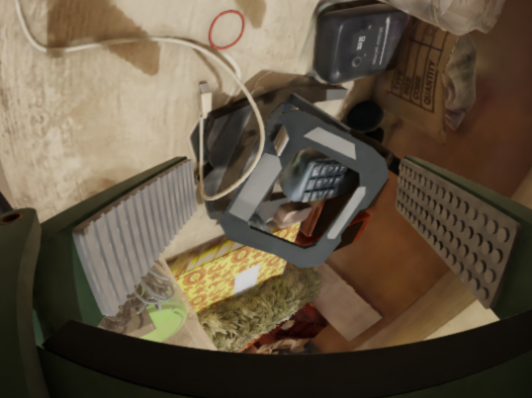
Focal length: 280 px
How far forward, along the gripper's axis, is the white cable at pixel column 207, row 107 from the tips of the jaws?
That'd be 10.1 cm.
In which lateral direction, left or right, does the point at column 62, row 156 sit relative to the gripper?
It's left for the point at column 62, row 156.
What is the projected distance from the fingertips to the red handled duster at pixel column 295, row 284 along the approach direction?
About 30.6 cm along the axis.
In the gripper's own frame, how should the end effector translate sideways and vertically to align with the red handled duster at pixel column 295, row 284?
Aligning the claw with the red handled duster at pixel column 295, row 284 in the tool frame takes 0.3 cm right and 29.3 cm down.
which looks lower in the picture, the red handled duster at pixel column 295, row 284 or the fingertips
The red handled duster at pixel column 295, row 284 is lower in the picture.
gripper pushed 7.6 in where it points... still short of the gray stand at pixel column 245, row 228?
No.
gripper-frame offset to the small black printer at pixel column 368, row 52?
It's 7.8 cm right, 8.8 cm up and 16.5 cm forward.
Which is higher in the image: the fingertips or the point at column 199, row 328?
The fingertips are higher in the image.
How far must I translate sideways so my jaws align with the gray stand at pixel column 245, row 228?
About 4.7 cm left.
